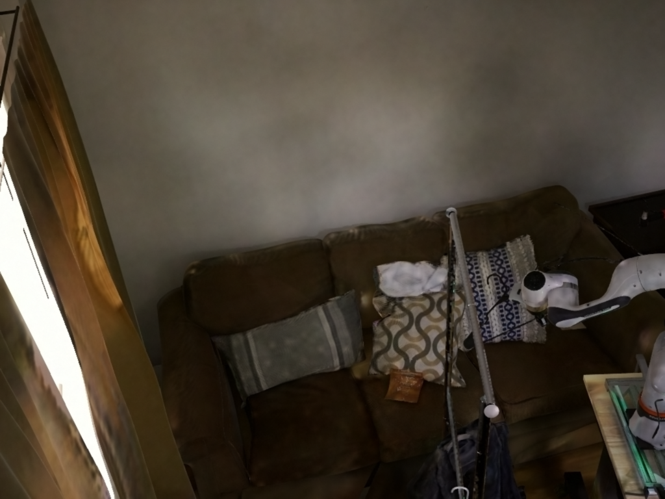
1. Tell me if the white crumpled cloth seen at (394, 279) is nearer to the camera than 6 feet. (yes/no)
no
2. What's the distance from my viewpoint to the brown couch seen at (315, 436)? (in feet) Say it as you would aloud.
ten feet
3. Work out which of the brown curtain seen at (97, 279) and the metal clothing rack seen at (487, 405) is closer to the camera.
the metal clothing rack
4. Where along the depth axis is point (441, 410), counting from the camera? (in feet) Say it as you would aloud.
eleven feet
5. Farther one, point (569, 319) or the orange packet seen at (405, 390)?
the orange packet seen at (405, 390)
